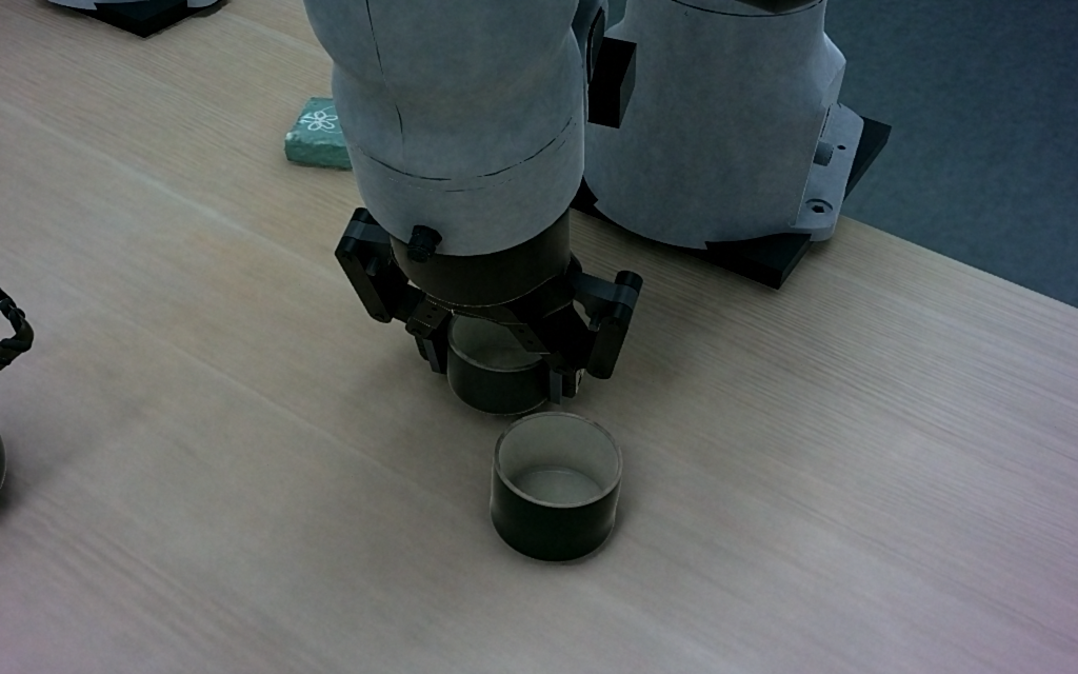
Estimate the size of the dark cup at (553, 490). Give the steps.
Physical span ≈ 6.8 cm
Endpoints: (545, 561), (564, 411)
Apparent span = sqrt((564 - 545)^2 + (561 - 411)^2) = 151 px
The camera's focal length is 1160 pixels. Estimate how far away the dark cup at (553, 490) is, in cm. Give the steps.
Depth = focal length * physical span / apparent span = 1160 * 6.8 / 151 = 52.2 cm
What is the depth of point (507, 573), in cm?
50.8
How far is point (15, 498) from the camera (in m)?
0.52
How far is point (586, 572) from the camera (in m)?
0.51
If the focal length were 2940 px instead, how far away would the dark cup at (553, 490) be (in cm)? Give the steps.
Depth = focal length * physical span / apparent span = 2940 * 6.8 / 151 = 132.4 cm
